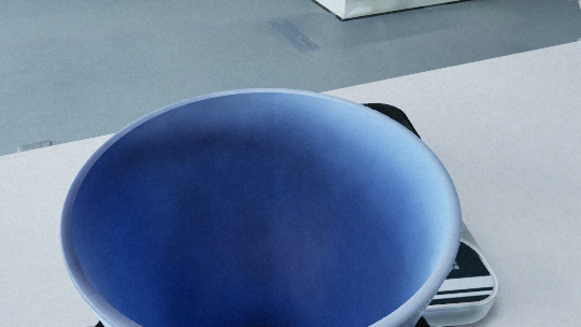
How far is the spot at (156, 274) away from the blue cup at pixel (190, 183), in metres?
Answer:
0.029 m
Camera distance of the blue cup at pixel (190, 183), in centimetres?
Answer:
12.9 cm
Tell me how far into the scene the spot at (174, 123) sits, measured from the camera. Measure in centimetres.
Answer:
11.7 cm
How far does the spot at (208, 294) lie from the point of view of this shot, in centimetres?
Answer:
15.2 cm
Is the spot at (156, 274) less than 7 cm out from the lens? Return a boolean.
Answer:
False
